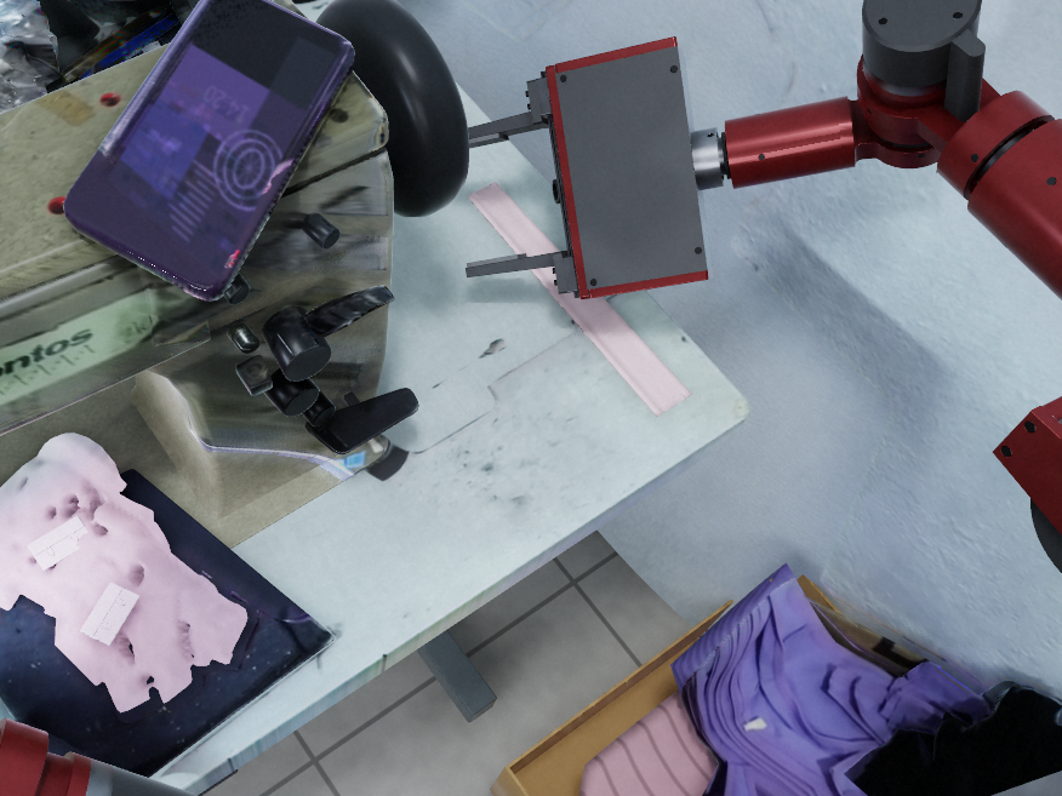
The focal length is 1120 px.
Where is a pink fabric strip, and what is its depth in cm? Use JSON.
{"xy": [610, 336], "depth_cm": 80.5}
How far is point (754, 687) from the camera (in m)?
1.138
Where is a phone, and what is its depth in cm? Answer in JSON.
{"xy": [262, 119], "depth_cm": 50.4}
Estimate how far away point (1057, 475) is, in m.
0.482
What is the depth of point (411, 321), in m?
0.797
